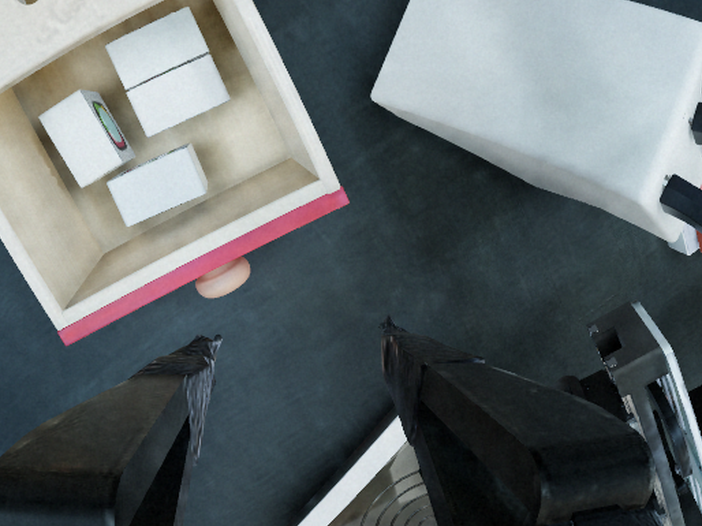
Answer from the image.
in the picture how much farther away the white block near (504, 92) is than pixel (536, 478)
(in cm)
~14 centimeters
I want to know how far pixel (384, 400) is from the camera. (in cm)
~34 centimeters
Which is farther away in this picture, the white sushi slice near (185, 85) or pixel (63, 350)?
pixel (63, 350)
Which of these is closer to the viewer: pixel (283, 362) or pixel (105, 134)?
pixel (105, 134)
depth from camera for pixel (355, 424)
(in cm)
~34 centimeters
Does pixel (320, 247) fall at a range of less than 56 centimeters from the camera? True or false?
true
how far the white sushi slice near (185, 85) from pixel (320, 247)
(in cm)
~11 centimeters
